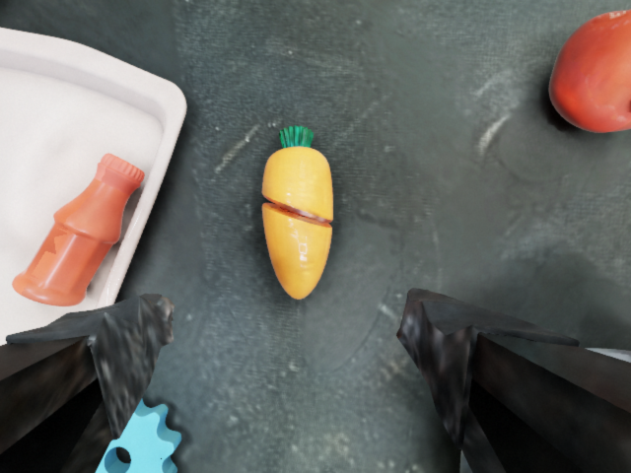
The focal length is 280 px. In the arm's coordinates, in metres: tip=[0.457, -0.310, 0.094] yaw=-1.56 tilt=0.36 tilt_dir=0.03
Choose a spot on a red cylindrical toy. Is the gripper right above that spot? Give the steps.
Red cylindrical toy: pixel (65, 249)
Where the gripper would land: (289, 293)
Error right in the picture ≈ -0.100 m
Error up in the picture ≈ 0.020 m
Picture right, in the arm's axes = (cos(yaw), sin(yaw)) = (cos(-1.56), sin(-1.56)) = (0.011, -1.000)
Picture up, in the arm's axes = (-sin(yaw), cos(yaw)) = (1.000, 0.011)
Move = error right × picture right + error up × picture up = -0.100 × (0.011, -1.000) + 0.020 × (1.000, 0.011) = (0.019, 0.100) m
New position = tip + move = (0.457, -0.310) + (0.019, 0.100) = (0.476, -0.210) m
Length of the move = √(0.019² + 0.100²) = 0.102 m
Lined up (within 0.02 m)? 0.102 ≥ 0.02, so no
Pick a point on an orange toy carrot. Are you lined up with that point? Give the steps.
Orange toy carrot: pixel (286, 171)
Where the gripper would land: (289, 293)
Error right in the picture ≈ 0.000 m
Error up in the picture ≈ 0.055 m
Picture right, in the arm's axes = (cos(yaw), sin(yaw)) = (cos(-1.56), sin(-1.56)) = (0.011, -1.000)
Picture up, in the arm's axes = (-sin(yaw), cos(yaw)) = (1.000, 0.011)
Move = error right × picture right + error up × picture up = 0.000 × (0.011, -1.000) + 0.055 × (1.000, 0.011) = (0.055, 0.001) m
New position = tip + move = (0.457, -0.310) + (0.055, 0.001) = (0.512, -0.309) m
Length of the move = √(0.055² + 0.001²) = 0.055 m
Lined up (within 0.02 m)? 0.055 ≥ 0.02, so no
